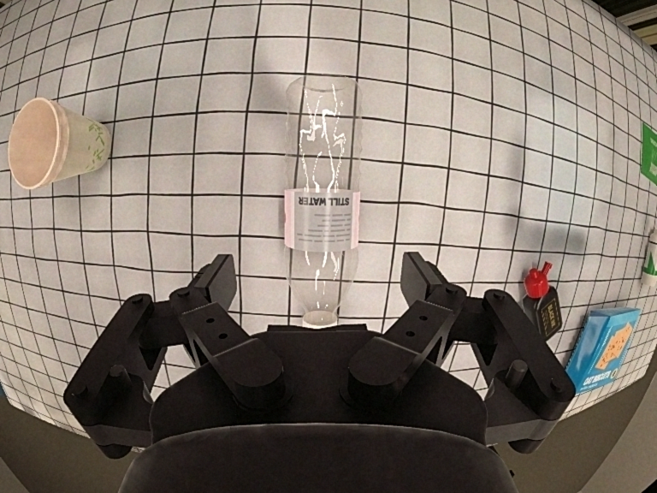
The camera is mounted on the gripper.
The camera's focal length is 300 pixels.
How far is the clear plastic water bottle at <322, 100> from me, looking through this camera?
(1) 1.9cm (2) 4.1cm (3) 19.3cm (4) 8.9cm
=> 3
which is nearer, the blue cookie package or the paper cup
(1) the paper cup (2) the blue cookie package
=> 1
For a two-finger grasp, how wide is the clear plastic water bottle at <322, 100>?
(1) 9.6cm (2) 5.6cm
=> 2
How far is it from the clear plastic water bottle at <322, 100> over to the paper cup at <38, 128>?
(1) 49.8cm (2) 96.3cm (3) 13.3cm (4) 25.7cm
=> 4
